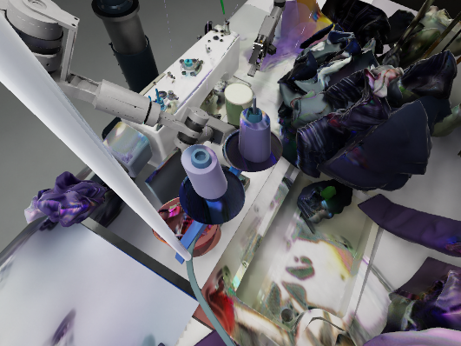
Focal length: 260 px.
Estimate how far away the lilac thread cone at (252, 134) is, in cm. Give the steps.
True size ≈ 6.8 cm
Endpoints: (238, 134), (270, 134)
Size in pixels = 270 - 238 = 32 px
Distance from the camera = focal length · true size / size in pixels = 260 · 6.8 / 32 = 55.2 cm
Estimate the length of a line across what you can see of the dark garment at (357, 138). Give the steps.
True size ≈ 48.7 cm
Endpoints: (293, 165), (450, 101)
Size in pixels = √((450 - 293)² + (165 - 101)²) = 170 px
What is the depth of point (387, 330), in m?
0.701
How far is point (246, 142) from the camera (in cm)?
53.0
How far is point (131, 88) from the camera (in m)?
1.219
